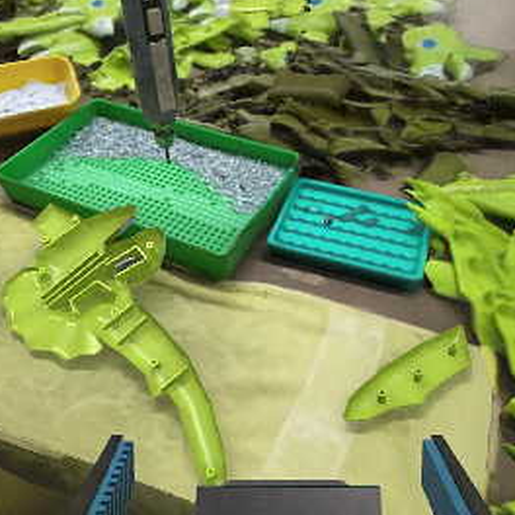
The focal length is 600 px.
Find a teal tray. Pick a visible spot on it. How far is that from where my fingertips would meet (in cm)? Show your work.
Where the fingertips would meet: at (277, 461), depth ≈ 19.1 cm
Teal tray: at (396, 250), depth ≈ 50.2 cm
Forward = object depth − fingertip depth = 50.2 − 19.1 = 31.1 cm
Right of the fingertips ≈ 10.5 cm
Down from the fingertips ≈ -3.4 cm
Straight-line distance = √(forward² + right² + down²) = √(31.1² + 10.5² + (-3.4)²) = 33.0 cm
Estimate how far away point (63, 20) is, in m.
0.791
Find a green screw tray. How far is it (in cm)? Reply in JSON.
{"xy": [190, 215], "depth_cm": 53.9}
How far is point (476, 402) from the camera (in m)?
0.400
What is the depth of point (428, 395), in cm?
40.5
